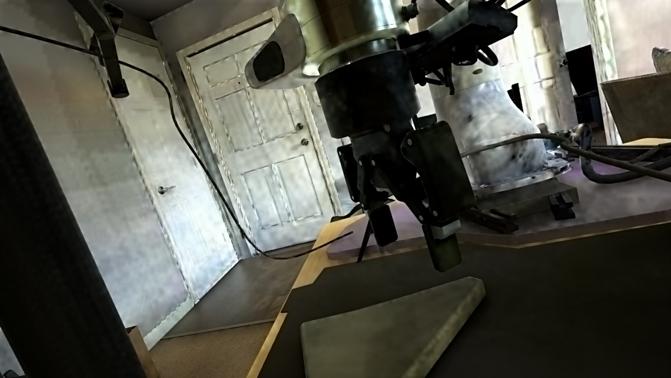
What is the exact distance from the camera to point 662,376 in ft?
0.61

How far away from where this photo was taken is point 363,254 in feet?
1.58

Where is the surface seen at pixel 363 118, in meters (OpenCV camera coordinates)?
(0.019, -0.050, 0.232)

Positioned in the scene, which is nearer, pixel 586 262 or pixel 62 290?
pixel 62 290

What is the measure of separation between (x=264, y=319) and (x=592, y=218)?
6.377 ft

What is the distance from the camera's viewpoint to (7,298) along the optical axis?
116 millimetres

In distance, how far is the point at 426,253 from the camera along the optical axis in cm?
43.6

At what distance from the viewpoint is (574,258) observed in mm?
324

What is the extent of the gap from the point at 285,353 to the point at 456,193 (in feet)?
0.75

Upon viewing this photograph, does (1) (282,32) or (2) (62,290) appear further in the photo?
(1) (282,32)

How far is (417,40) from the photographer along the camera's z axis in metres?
0.26

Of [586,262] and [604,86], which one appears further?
[604,86]

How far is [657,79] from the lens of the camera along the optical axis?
1.21m

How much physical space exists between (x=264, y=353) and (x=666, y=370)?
30.4cm

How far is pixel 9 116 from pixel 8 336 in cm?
8.1

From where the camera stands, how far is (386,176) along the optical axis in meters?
0.24

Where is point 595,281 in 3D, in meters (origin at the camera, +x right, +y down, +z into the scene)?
(0.224, 0.079, 0.282)
